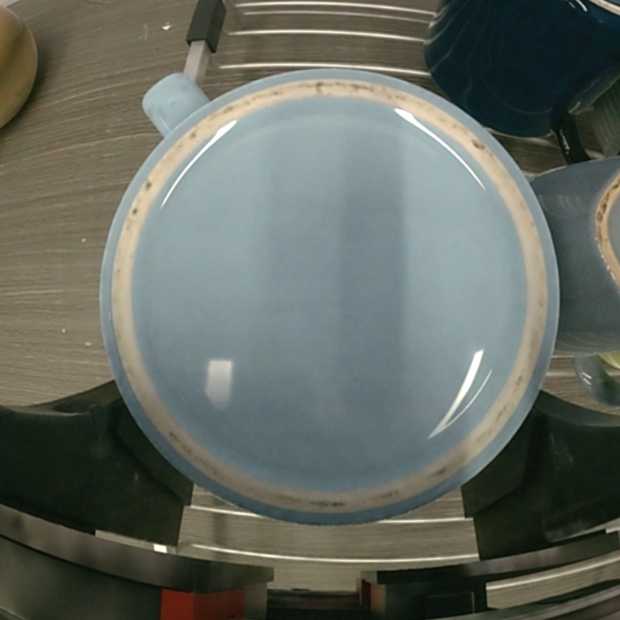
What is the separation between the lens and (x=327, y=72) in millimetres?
74

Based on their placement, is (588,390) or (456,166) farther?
(588,390)

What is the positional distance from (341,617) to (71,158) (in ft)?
0.93

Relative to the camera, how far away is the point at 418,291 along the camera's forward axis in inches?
2.85

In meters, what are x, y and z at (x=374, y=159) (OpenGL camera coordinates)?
(0.013, 0.030, -0.074)

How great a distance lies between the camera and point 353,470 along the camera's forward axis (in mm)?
71

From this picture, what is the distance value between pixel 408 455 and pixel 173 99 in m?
0.10

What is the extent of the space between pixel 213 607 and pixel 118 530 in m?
0.06

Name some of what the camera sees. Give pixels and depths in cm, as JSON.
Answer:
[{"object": "dark blue cup", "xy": [556, 13], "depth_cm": 7.9}, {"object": "light blue cup", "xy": [354, 317], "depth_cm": 7.3}, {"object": "metal dish rack", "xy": [211, 9], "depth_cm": 13.8}]

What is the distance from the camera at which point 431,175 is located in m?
0.07

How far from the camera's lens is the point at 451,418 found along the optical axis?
0.232ft

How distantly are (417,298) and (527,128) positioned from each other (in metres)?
0.13

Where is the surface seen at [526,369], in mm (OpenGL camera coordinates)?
(43, -12, -69)

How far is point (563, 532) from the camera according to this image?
2.29 inches

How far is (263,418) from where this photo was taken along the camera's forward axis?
0.239ft

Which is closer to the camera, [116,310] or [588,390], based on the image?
[116,310]

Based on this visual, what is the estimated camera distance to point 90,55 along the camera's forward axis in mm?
217
